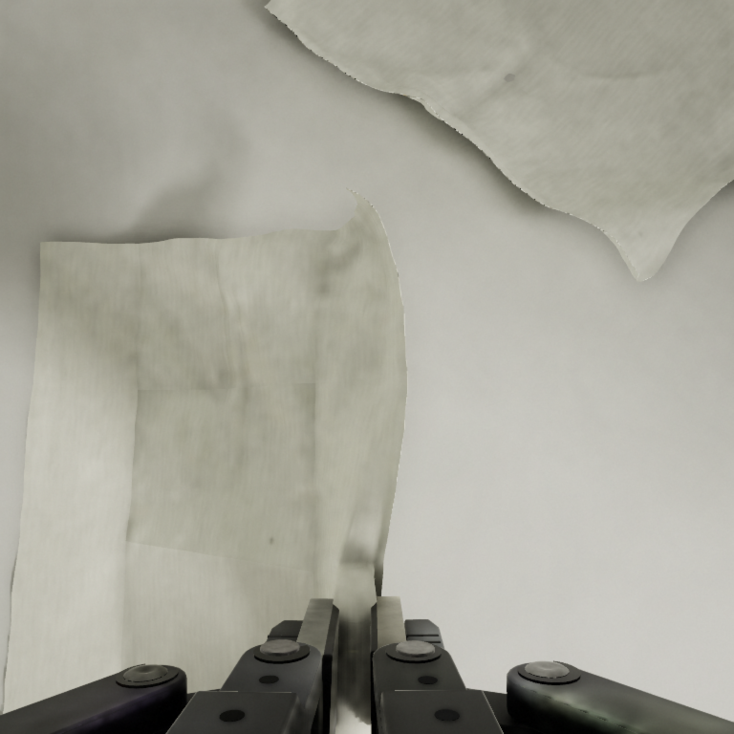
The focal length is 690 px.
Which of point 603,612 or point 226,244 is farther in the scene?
point 603,612

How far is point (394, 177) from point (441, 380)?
73 mm

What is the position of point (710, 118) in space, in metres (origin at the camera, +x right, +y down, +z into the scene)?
(0.119, -0.086, 0.237)

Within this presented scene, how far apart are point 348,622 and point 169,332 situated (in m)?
0.13

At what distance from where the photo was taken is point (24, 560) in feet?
0.74

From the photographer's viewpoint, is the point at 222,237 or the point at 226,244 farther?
the point at 222,237

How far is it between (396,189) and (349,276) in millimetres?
68

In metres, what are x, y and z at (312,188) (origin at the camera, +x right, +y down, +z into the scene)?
(-0.019, -0.062, 0.240)

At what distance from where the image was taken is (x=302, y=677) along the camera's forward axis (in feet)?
0.31

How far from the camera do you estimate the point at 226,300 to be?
20.6 centimetres

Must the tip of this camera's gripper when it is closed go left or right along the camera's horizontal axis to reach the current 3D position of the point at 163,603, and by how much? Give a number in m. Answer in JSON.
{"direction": "left", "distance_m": 0.060}

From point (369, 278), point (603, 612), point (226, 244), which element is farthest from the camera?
point (603, 612)

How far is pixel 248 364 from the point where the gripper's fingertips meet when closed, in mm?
90

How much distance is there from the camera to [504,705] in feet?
0.33

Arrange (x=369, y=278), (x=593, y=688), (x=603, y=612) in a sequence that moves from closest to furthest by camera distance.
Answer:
(x=593, y=688) → (x=369, y=278) → (x=603, y=612)

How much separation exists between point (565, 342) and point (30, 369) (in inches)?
7.20

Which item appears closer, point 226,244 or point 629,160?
point 226,244

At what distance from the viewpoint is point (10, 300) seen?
23.5cm

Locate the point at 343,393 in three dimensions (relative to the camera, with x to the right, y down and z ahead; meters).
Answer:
(-0.006, 0.007, 0.176)

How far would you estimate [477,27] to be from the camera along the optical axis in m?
0.24

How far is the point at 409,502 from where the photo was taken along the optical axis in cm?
23.0

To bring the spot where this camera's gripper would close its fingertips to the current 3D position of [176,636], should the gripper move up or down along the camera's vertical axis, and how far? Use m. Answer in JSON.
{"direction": "down", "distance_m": 0.023}

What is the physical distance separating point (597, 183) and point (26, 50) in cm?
20.5

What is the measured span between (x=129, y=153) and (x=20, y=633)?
165 mm

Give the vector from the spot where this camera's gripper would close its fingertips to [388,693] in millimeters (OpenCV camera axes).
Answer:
(5, -22, -67)

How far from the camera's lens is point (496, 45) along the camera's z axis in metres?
0.24

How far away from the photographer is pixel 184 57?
0.24 meters
